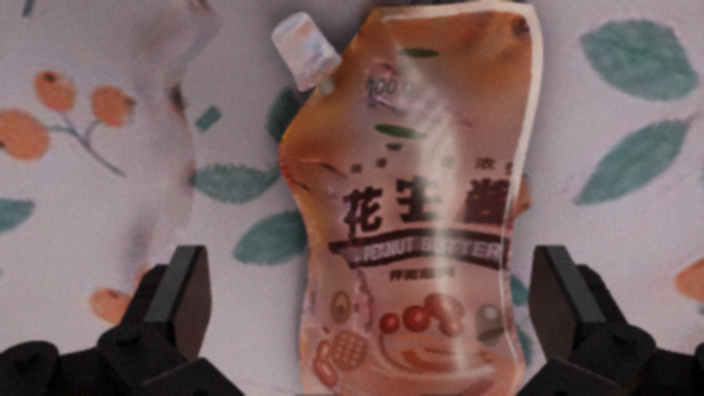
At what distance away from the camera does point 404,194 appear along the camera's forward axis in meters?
0.271

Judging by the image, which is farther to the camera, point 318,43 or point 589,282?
point 318,43

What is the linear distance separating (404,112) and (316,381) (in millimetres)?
129

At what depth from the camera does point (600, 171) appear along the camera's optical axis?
0.945 feet

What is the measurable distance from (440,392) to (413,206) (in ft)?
0.290

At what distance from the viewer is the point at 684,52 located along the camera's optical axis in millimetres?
268

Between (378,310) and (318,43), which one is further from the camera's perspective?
(378,310)

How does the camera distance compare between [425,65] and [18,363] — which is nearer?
[18,363]

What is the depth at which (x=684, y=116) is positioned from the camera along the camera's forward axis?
0.912 feet

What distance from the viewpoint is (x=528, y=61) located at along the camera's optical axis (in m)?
0.260

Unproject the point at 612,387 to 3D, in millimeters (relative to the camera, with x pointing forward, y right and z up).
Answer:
(125, 45, -33)

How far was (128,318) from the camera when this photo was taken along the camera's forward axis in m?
0.161

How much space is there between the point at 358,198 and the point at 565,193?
0.086 m

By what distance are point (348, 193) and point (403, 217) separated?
0.023 meters

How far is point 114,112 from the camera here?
280mm

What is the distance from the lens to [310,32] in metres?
0.245

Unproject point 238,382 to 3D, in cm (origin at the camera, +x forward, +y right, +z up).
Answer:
(33.4, -5.3, -8.6)
